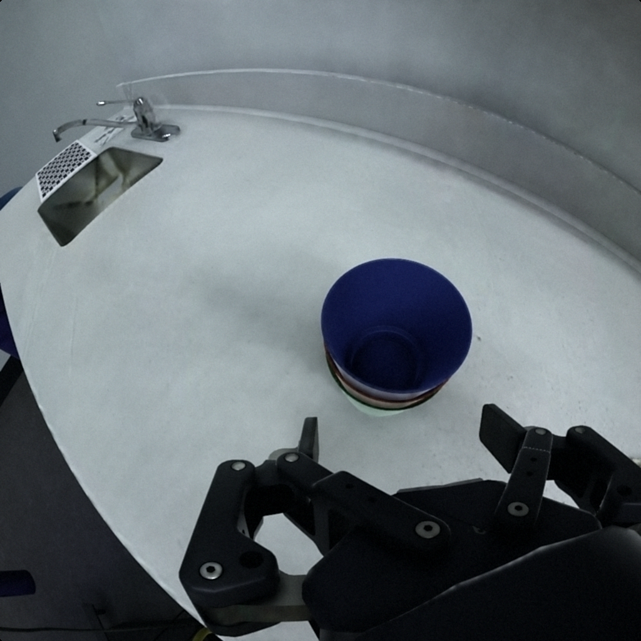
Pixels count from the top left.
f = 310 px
Question: Compared with point column 102, row 446, is the checkered board at column 53, row 174 closer to the camera?
Answer: no

Question: What's the distance from my viewpoint to the blue cup at column 380, row 317? Roughly is fine.
Answer: 21 centimeters

Question: Depth estimate for point column 367, row 457, please. Roughly is fine.
Answer: 22 centimeters

Question: what is distance of point column 268, row 332 to the camera
Roughly is fine.
Answer: 28 centimeters

Question: Estimate the distance that separates the checkered board at column 53, row 174 and the blue cup at column 380, row 317. Roughly is fine.
Answer: 98 centimeters

Question: how far away is point column 54, row 400 from the camera in this shot
Roughly is fine.
Answer: 26 centimeters

Question: Give me the range from the camera to point column 372, row 295. Roughly is fine.
Answer: 19 centimeters

